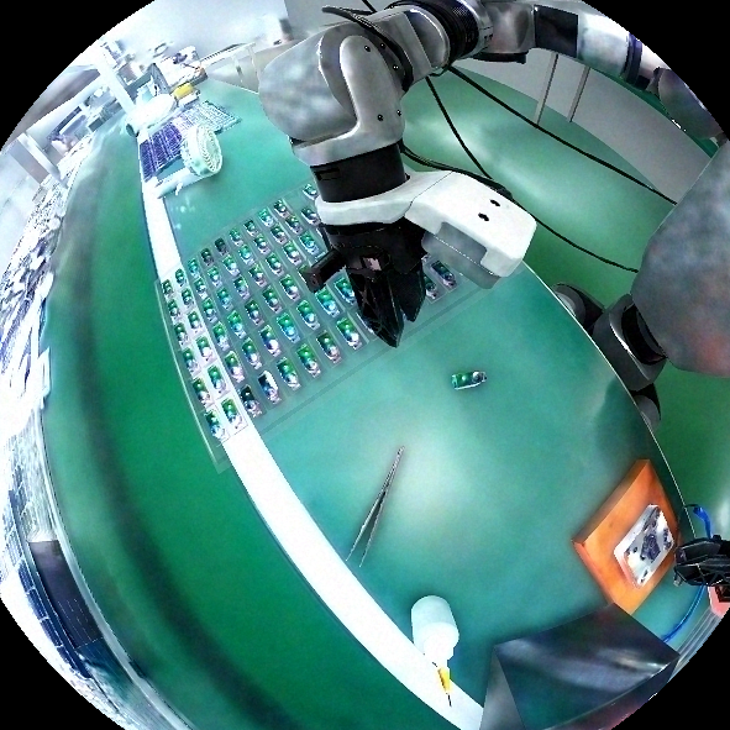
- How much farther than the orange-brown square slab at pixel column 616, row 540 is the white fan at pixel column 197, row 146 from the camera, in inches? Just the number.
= 6.1
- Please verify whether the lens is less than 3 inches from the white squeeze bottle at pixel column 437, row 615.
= Nope.
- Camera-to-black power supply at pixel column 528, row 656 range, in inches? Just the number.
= 5.4
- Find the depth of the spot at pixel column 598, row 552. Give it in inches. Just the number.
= 7.1
